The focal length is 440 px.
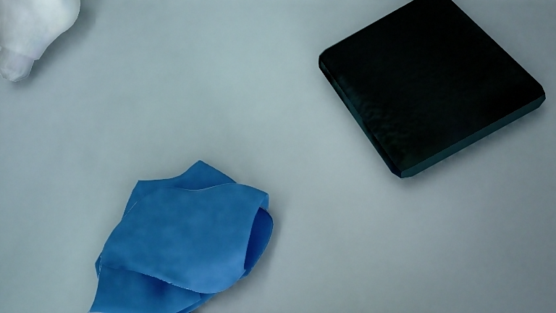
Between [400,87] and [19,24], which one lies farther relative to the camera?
[19,24]

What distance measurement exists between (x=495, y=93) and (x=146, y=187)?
0.22 meters

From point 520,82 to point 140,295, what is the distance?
0.796 ft

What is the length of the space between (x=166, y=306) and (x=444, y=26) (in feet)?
0.78

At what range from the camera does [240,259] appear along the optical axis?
234 millimetres

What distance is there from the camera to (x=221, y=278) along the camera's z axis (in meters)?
0.24

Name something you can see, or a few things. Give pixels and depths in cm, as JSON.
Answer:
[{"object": "blue cloth", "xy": [169, 236], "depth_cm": 25.2}]

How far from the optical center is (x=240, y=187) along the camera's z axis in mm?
254

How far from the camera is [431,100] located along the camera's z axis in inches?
9.95

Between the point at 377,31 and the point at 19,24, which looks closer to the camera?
the point at 377,31

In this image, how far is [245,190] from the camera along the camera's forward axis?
25.0cm

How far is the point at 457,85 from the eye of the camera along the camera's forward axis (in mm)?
252

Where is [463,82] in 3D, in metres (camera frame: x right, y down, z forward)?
(0.108, -0.043, 0.252)

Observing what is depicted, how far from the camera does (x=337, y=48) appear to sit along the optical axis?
0.943 ft

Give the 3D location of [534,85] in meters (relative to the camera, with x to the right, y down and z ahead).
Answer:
(0.142, -0.039, 0.241)

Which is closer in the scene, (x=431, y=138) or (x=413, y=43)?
(x=431, y=138)

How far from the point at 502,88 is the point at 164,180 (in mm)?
212

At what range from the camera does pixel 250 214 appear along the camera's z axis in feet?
0.78
